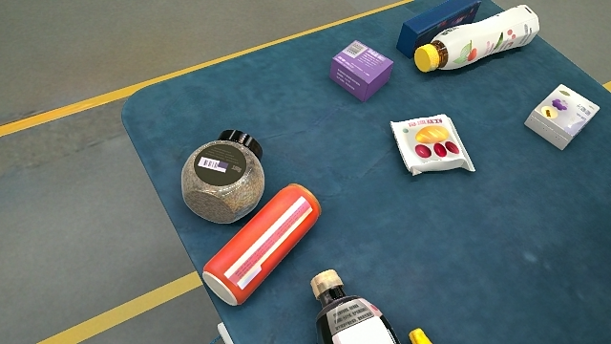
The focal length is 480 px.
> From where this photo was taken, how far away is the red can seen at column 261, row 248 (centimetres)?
The depth is 50.4cm.
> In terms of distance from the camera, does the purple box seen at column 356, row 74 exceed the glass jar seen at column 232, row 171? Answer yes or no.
yes
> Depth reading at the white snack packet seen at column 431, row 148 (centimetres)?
Its depth is about 63.6cm.
